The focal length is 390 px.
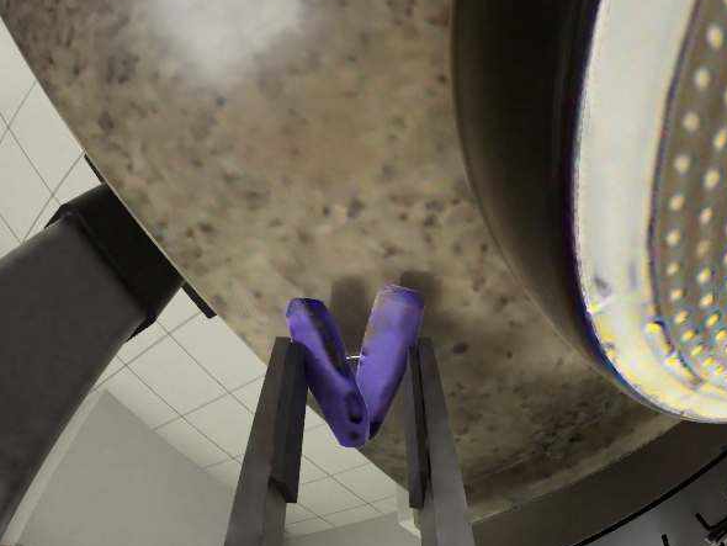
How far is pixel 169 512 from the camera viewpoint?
141.3 cm

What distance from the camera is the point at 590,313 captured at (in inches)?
3.08

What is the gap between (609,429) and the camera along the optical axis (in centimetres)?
16.2

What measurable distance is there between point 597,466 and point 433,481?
5.92 inches

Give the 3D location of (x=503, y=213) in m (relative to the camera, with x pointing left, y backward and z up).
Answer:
(-0.035, -0.092, 0.015)

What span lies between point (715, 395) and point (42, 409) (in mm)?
337

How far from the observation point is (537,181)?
0.230ft

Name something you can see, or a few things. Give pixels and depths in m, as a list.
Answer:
- purple clip (309, 318): 0.101 m

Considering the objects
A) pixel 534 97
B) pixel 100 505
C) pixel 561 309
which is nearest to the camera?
pixel 534 97

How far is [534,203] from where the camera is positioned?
0.075 metres

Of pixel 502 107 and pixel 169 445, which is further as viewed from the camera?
pixel 169 445

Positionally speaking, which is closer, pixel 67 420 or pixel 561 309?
pixel 561 309

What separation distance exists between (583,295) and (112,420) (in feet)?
6.312

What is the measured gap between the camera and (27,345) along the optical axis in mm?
192

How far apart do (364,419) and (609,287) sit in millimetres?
82

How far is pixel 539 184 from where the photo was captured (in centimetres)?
7.0

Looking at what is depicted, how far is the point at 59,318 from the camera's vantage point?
22.7 cm

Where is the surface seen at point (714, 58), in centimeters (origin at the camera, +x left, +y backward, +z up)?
(-5.8, -3.9, 3.5)
